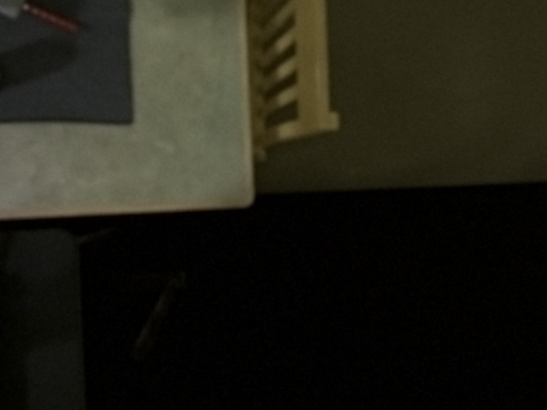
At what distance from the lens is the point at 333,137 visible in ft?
5.392

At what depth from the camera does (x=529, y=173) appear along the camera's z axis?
1764mm

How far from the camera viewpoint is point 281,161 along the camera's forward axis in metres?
1.620

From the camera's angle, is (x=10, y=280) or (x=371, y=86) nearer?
(x=10, y=280)

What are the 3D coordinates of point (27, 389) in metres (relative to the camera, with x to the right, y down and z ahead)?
(-0.462, 0.347, 0.843)

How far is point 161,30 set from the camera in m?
0.826

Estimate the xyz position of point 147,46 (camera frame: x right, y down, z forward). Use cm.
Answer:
(-24.3, -31.3, 82.3)

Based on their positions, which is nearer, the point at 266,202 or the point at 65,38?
the point at 65,38

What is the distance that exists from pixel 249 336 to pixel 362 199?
2.258 feet

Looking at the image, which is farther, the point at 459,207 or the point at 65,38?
the point at 459,207

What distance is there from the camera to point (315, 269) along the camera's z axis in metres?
1.637

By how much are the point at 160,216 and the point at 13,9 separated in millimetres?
997

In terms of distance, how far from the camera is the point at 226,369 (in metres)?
1.604

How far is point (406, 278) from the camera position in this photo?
5.538ft

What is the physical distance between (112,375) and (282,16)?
1350 millimetres

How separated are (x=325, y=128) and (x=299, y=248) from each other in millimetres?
941

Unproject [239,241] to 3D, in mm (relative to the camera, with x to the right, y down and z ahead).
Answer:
(-125, 134, 1596)

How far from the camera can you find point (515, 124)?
68.84 inches

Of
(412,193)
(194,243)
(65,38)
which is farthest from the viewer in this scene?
(412,193)

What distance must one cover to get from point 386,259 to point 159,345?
92.8cm

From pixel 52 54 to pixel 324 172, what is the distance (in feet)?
3.467

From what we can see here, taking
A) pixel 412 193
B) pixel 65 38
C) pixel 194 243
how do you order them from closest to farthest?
1. pixel 65 38
2. pixel 194 243
3. pixel 412 193

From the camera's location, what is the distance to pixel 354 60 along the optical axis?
1.646 metres
